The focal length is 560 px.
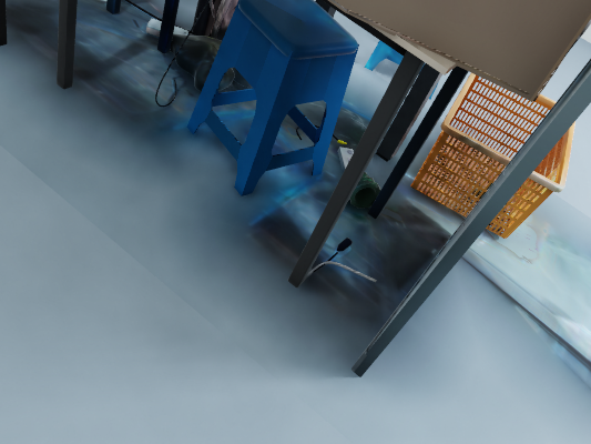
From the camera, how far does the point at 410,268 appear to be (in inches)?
64.48

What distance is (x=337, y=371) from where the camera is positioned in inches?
51.88

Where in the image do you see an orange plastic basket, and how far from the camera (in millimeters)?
(490, 153), 1665 millimeters

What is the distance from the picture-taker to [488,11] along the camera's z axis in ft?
2.905

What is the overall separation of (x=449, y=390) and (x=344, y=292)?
0.357 metres

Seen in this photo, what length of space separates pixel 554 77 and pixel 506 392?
86.23 inches

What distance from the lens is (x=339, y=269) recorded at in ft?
5.061

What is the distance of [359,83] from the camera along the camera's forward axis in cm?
227.8

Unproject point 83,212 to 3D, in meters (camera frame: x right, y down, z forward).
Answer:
(-0.524, -0.023, 1.392)

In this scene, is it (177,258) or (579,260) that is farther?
(579,260)

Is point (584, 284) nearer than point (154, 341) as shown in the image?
No

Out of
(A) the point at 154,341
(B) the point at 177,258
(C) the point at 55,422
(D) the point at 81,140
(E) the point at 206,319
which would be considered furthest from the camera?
(D) the point at 81,140

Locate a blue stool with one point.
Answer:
(283, 71)

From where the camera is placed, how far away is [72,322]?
1.189 meters

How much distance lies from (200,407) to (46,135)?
86.3cm

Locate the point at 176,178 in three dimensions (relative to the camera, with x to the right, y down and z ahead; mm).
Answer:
(-333, -123, 1577)

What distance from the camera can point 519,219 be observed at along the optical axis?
177.9 cm

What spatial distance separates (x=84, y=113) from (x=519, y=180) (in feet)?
4.095

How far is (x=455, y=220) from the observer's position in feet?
6.117
